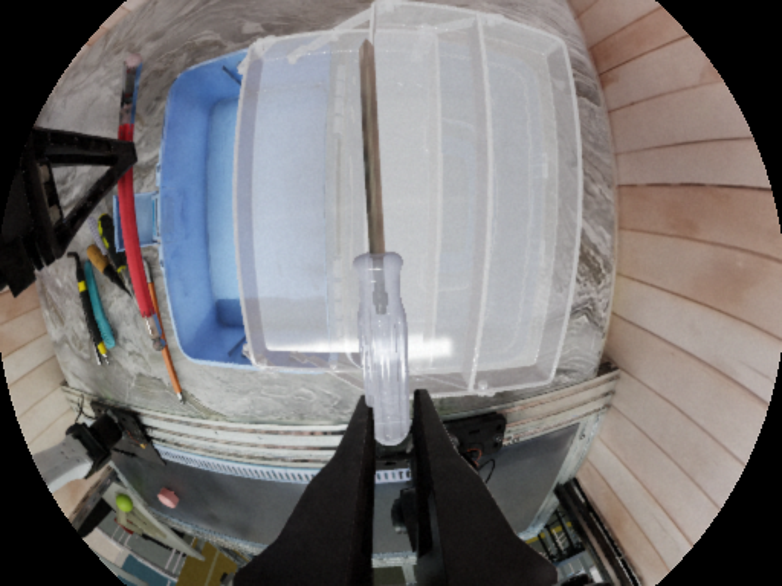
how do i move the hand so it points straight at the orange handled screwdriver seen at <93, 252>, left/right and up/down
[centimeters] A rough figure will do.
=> 40cm left / 3cm up.
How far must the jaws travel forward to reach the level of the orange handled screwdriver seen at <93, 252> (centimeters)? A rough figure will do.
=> 15cm.
